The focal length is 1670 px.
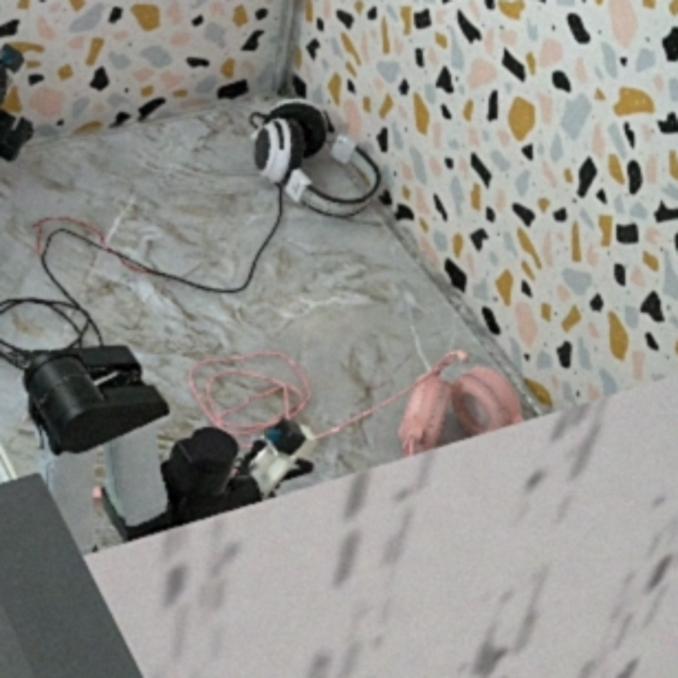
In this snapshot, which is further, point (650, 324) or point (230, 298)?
point (230, 298)

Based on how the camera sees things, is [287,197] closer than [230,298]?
No

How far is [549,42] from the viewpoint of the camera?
2.169m

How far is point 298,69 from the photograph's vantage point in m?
2.780

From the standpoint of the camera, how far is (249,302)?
94.44 inches

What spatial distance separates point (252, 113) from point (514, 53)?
61.0cm

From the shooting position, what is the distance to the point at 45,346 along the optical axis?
7.467 feet

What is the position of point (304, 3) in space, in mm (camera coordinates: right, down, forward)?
(-55, -542, 2699)

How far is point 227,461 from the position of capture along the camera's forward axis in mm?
1869

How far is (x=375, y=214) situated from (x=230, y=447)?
78.3 cm

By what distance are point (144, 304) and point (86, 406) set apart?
725mm

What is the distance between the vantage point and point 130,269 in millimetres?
2413

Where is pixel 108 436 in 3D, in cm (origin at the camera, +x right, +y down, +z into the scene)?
(-23.4, 10.0, 169.4)

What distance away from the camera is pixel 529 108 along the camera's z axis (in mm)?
2241

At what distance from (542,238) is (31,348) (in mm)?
710

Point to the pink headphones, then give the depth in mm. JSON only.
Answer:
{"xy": [487, 399], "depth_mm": 2199}

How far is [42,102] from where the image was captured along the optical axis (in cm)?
262.3
